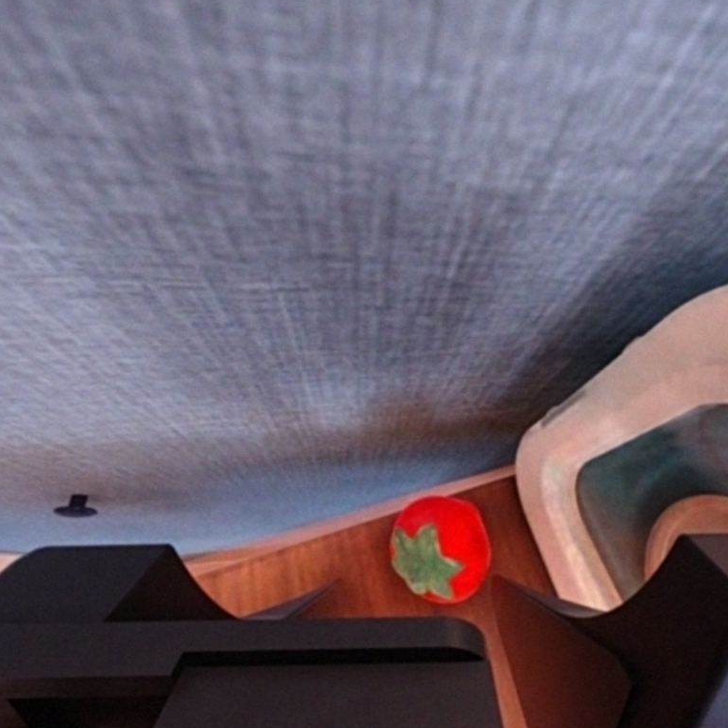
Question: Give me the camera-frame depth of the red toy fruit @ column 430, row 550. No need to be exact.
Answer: I'd say 0.13 meters.

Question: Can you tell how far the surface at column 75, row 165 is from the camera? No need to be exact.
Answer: That's 0.08 meters.

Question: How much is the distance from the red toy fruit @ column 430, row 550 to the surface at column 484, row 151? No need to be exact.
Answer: About 0.12 meters apart.

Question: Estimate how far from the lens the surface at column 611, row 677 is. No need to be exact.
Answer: 0.05 meters, roughly.

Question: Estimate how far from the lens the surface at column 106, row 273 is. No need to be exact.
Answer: Approximately 0.11 meters.

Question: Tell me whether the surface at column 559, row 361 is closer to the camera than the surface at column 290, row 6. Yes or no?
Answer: No

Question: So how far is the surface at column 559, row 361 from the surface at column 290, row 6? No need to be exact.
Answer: About 0.14 meters.

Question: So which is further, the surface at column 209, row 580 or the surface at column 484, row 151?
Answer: The surface at column 209, row 580 is further away.

